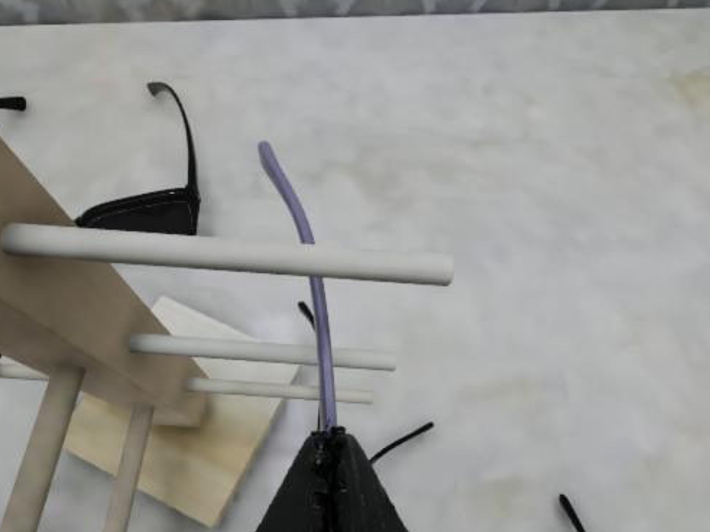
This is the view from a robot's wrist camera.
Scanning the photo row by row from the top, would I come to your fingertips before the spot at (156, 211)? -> No
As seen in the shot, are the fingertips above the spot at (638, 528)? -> Yes
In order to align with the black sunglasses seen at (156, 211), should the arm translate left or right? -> Left
